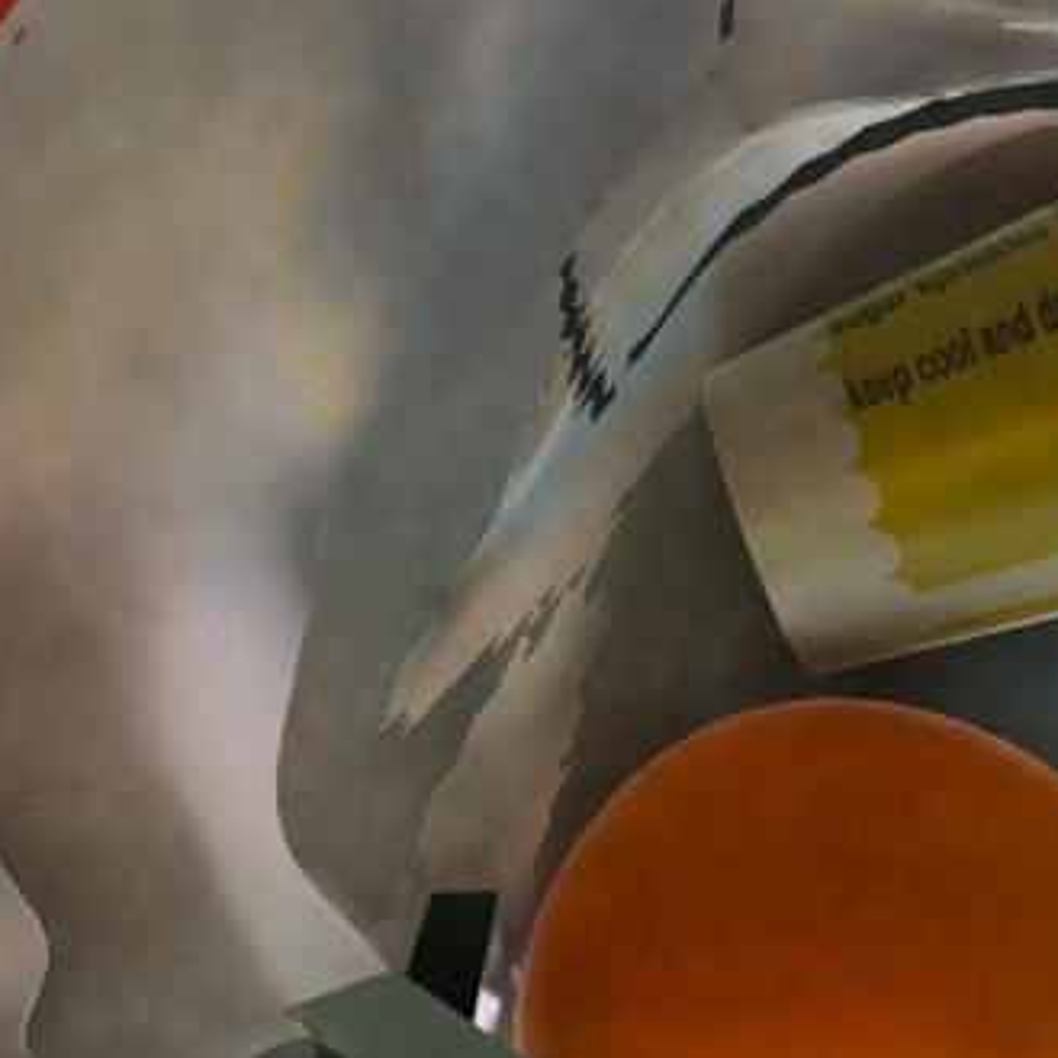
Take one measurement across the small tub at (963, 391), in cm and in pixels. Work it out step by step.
True size ≈ 3.9 cm
Edge pixels: (922, 267), (1040, 620)
Size in pixels = √((1040 − 922)² + (620 − 267)²) = 372 px
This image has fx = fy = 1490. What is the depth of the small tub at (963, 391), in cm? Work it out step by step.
Distance from the camera = focal length × true size / size in pixels = 1490 × 3.9 / 372 = 15.6 cm
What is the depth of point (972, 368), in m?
0.145
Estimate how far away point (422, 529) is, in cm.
16.8
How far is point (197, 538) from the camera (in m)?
0.186
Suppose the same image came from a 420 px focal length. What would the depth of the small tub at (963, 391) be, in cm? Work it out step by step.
Distance from the camera = focal length × true size / size in pixels = 420 × 3.9 / 372 = 4.4 cm
